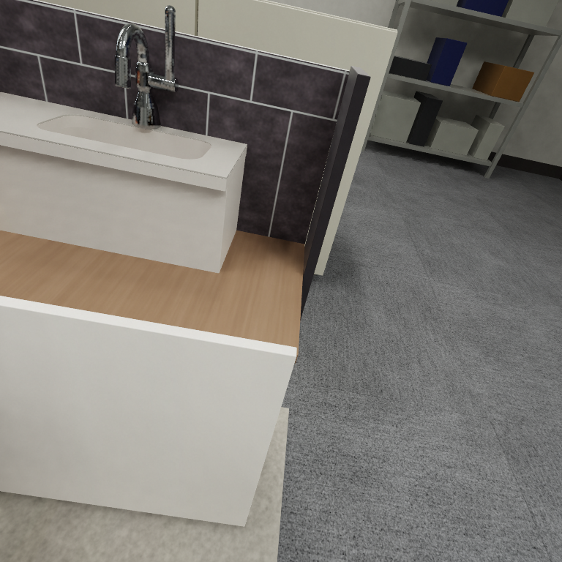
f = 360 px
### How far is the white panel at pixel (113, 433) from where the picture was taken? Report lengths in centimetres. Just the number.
43.4

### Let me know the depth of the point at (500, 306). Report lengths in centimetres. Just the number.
130.6

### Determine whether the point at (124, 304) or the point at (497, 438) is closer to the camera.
point at (124, 304)

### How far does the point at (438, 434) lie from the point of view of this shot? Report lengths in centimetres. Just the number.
81.7

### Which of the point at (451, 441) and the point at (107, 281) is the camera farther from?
point at (451, 441)

